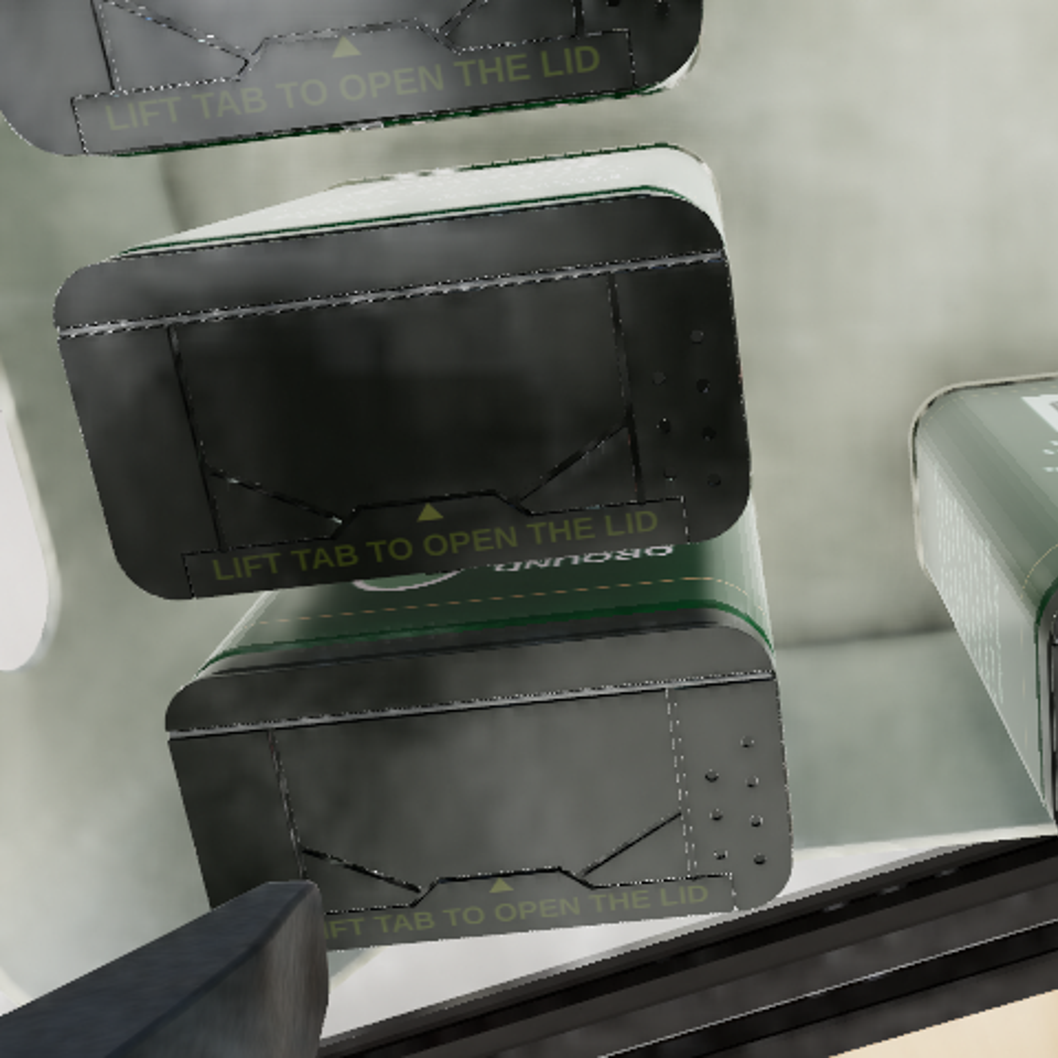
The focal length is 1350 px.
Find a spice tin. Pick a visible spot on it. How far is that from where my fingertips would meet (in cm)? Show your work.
Where the fingertips would meet: pixel (835, 953), depth ~ 10.7 cm
Spice tin: pixel (602, 294), depth ~ 11.4 cm
Forward = object depth - fingertip depth = 11.4 - 10.7 = 0.7 cm
Right of the fingertips ~ -1.9 cm
Down from the fingertips ~ -5.3 cm
Total distance = sqrt(forward**2 + right**2 + down**2) = sqrt(0.7**2 + (-1.9)**2 + (-5.3)**2) = 5.7 cm
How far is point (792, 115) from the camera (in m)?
0.187
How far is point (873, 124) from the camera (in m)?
0.187
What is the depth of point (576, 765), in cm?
12.7
